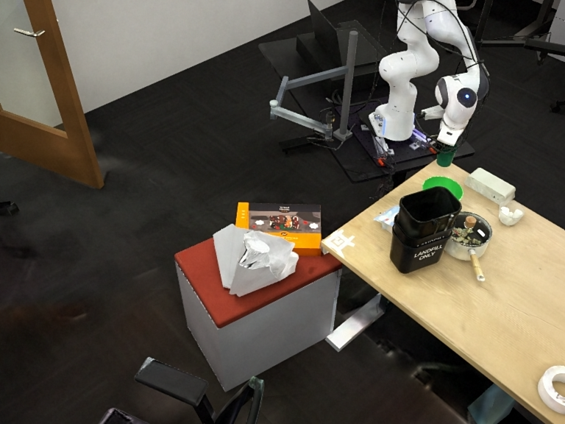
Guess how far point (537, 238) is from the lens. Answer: Around 213 centimeters.
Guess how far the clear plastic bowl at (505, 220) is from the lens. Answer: Around 215 centimeters.
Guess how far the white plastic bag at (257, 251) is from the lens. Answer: Around 196 centimeters.
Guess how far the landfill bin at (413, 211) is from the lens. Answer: Around 193 centimeters.
